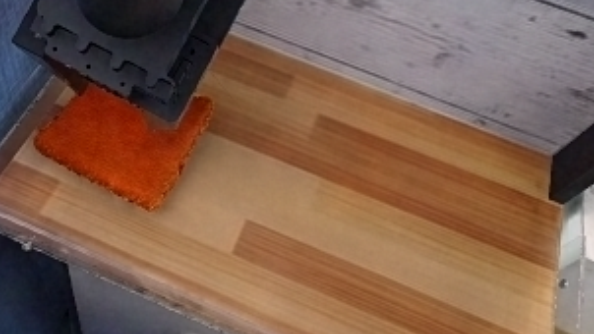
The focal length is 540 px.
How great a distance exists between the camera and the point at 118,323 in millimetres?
503

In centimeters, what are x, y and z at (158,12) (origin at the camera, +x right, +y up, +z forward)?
(-6.5, 7.2, 24.6)

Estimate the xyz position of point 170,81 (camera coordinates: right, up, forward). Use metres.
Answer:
(-0.063, 0.043, 0.262)

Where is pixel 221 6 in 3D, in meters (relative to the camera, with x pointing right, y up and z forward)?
(-0.043, 0.087, 0.295)

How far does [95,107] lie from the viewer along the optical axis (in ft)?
1.282

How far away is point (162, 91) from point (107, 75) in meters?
0.029

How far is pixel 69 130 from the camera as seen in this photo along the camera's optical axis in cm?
37.5

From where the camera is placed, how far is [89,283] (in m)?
0.439

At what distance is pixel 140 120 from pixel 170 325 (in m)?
0.183

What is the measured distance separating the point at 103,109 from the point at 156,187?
0.082 metres

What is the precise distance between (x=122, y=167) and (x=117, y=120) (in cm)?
4.3

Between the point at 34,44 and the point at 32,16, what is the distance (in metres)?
0.016

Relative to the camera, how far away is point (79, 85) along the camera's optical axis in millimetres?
338

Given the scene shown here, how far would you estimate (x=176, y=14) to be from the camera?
10.50 inches

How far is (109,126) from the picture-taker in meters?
0.386

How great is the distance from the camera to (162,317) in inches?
17.46

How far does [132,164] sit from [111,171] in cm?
1.7

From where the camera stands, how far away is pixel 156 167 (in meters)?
0.375
